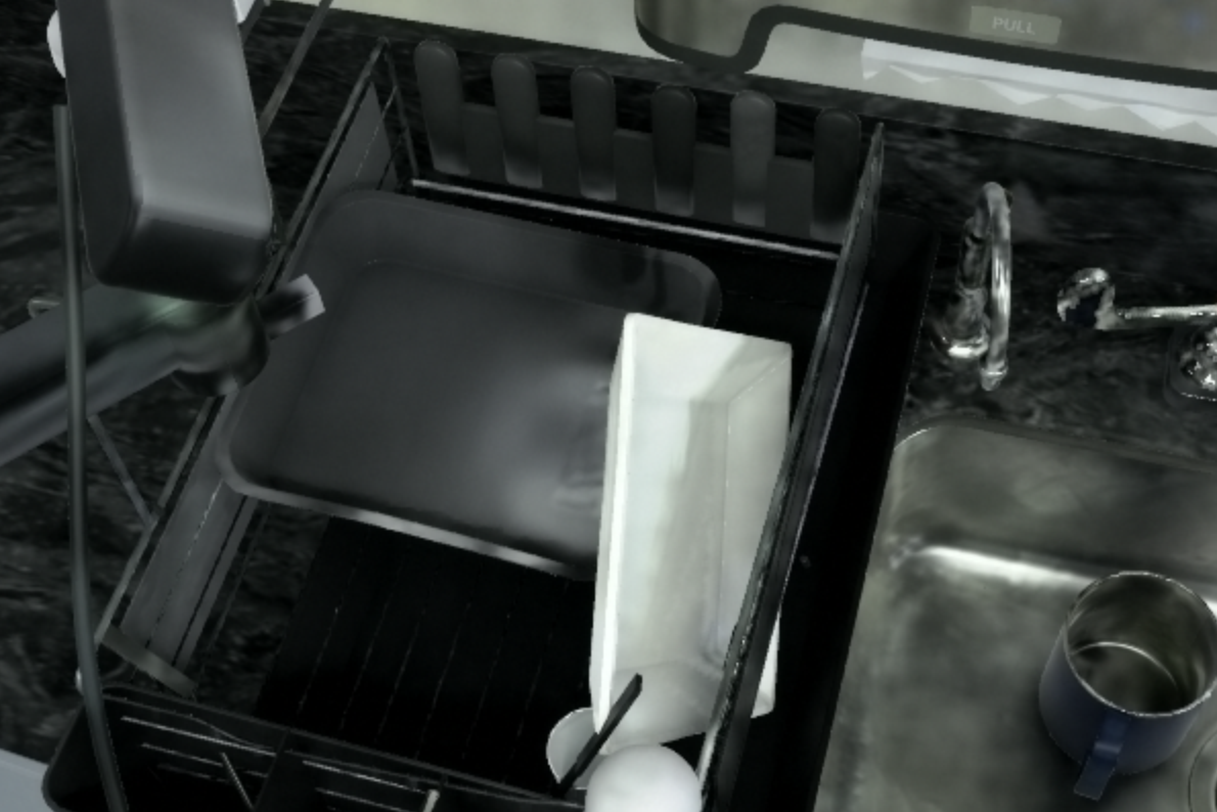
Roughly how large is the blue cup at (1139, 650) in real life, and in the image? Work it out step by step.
Physical span ~ 12.2 cm
Edge pixels: (1075, 758), (1180, 583)
Span in the image = sqrt((1180 - 1075)**2 + (758 - 583)**2) = 204 px
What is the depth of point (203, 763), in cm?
87.1
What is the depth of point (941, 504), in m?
1.13
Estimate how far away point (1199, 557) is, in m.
1.10
